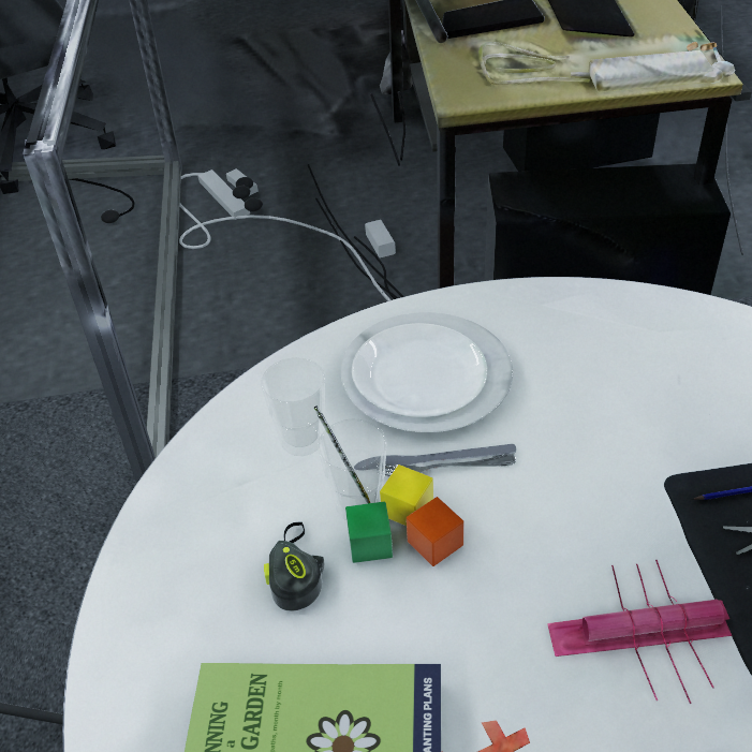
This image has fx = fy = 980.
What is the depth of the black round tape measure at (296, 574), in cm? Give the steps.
True size ≈ 8.3 cm
Opposite edges: (276, 542), (313, 602)
Size in the image = sqrt((313 - 276)^2 + (602 - 542)^2) = 70 px
Distance = focal length * true size / size in the image = 980 * 8.3 / 70 = 116.2 cm
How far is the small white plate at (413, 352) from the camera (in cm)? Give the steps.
True size ≈ 19.0 cm
Opposite edges: (351, 370), (488, 370)
Size in the image = 488 - 351 = 137 px
Distance = focal length * true size / size in the image = 980 * 19.0 / 137 = 135.9 cm
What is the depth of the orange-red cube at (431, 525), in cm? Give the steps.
True size ≈ 6.7 cm
Opposite edges: (419, 508), (451, 553)
Size in the image = sqrt((451 - 419)^2 + (553 - 508)^2) = 55 px
Distance = focal length * true size / size in the image = 980 * 6.7 / 55 = 119.4 cm
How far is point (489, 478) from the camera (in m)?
1.255
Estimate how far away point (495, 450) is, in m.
1.284
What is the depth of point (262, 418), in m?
1.357
